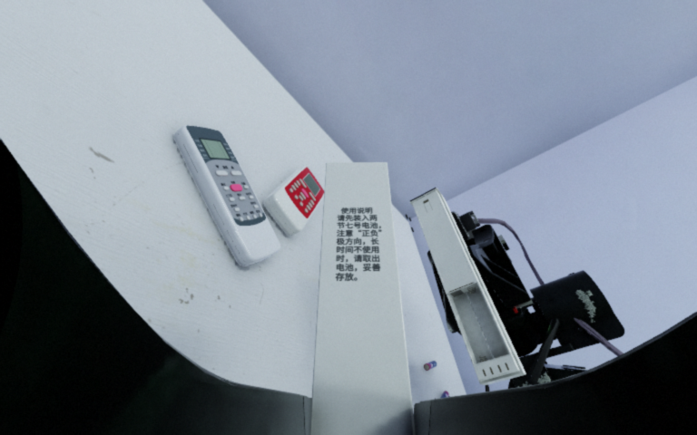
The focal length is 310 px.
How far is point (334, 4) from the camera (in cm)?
50.5
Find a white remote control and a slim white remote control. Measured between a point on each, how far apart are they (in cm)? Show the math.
White remote control: at (202, 145), depth ≈ 27.4 cm
Slim white remote control: at (447, 246), depth ≈ 24.3 cm
Gap in the image plane ≈ 22.3 cm
Depth gap = 27.4 − 24.3 = 3.1 cm
Straight-line distance = √(gap in the image plane² + depth gap²) = √(22.3² + 3.1²) = 22.5 cm
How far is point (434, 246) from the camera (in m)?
0.249
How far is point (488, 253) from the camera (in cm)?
31.4
